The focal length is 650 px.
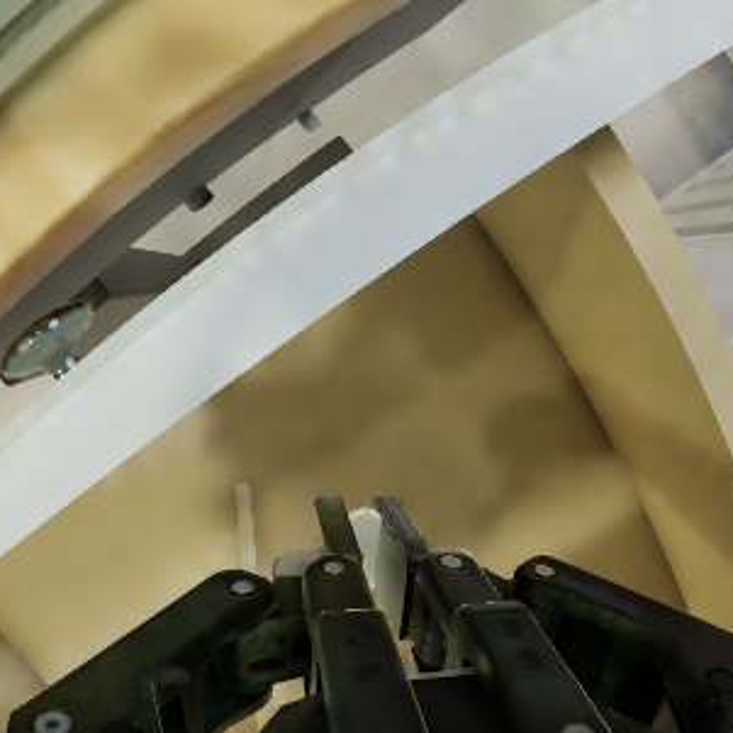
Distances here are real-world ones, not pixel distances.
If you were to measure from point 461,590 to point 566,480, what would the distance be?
0.133 meters

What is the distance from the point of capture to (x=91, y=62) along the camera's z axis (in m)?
0.140

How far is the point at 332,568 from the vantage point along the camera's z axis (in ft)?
0.394

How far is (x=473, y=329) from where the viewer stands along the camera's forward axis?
0.226 metres

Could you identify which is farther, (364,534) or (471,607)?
(364,534)

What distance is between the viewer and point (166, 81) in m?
0.142

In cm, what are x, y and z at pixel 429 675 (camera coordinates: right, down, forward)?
(1.2, 4.9, 9.5)

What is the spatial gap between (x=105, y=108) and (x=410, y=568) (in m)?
0.129

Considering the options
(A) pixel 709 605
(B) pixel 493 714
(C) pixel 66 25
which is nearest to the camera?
(B) pixel 493 714

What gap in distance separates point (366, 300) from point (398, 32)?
0.093m

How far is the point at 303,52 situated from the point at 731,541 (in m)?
0.173

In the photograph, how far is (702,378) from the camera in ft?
0.427

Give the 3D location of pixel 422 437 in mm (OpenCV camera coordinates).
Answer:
(20, 25, 230)

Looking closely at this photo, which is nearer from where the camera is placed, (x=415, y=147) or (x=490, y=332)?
(x=415, y=147)

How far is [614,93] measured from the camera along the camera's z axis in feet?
0.316

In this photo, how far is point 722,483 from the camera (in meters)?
0.146

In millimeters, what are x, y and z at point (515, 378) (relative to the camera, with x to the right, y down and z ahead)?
(53, 3, 229)

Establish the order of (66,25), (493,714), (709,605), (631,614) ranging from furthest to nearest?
(709,605) → (66,25) → (631,614) → (493,714)

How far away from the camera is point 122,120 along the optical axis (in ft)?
0.467

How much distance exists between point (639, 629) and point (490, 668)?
3.6 centimetres

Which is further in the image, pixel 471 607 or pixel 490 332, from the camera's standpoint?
pixel 490 332

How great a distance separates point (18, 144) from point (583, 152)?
13.1cm

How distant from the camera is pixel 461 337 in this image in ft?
0.743
